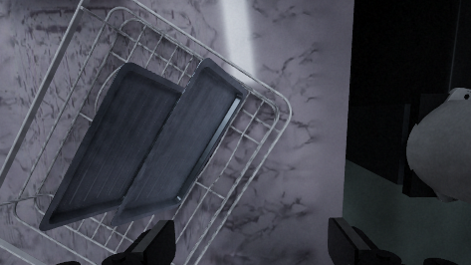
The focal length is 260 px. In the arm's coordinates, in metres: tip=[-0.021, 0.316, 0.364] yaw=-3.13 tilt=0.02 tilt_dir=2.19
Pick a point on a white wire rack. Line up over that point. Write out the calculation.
White wire rack: at (77, 14)
Where the gripper would land: (250, 151)
Offset right in the image: about -0.212 m
Offset up in the image: about 0.190 m
Image right, in the arm's axes = (cos(yaw), sin(yaw)) = (cos(-3.13), sin(-3.13)) = (-1.000, -0.012)
Image up, in the arm's axes = (-sin(yaw), cos(yaw)) = (0.012, -1.000)
Move = offset right * image right + offset up * image up = -0.212 * (-1.000, -0.012) + 0.190 * (0.012, -1.000) = (0.214, -0.187) m
Target = tip + move = (-0.021, 0.316) + (0.214, -0.187) = (0.193, 0.129) m
Distance to move = sqrt(0.214^2 + (-0.187)^2) = 0.284 m
Lined up before the move (within 0.02 m)? 0.284 >= 0.02, so no
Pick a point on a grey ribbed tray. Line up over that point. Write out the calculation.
Grey ribbed tray: at (167, 164)
Where the gripper would land: (250, 151)
Offset right in the image: about -0.111 m
Offset up in the image: about -0.001 m
Image right, in the arm's axes = (cos(yaw), sin(yaw)) = (cos(-3.13), sin(-3.13)) = (-1.000, -0.012)
Image up, in the arm's axes = (-sin(yaw), cos(yaw)) = (0.012, -1.000)
Move = offset right * image right + offset up * image up = -0.111 * (-1.000, -0.012) + (-0.001) * (0.012, -1.000) = (0.111, 0.002) m
Target = tip + move = (-0.021, 0.316) + (0.111, 0.002) = (0.090, 0.318) m
Distance to move = sqrt(0.111^2 + 0.002^2) = 0.111 m
Lined up before the move (within 0.02 m)? 0.111 >= 0.02, so no
